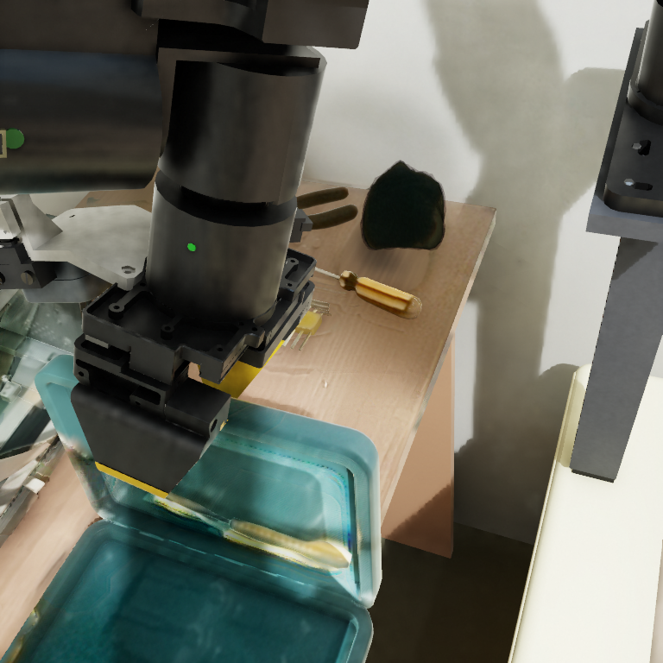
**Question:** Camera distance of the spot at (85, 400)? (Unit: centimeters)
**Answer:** approx. 29.3 cm

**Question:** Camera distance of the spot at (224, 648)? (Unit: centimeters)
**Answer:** approx. 43.4 cm

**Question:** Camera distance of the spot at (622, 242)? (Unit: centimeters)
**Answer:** approx. 47.7 cm

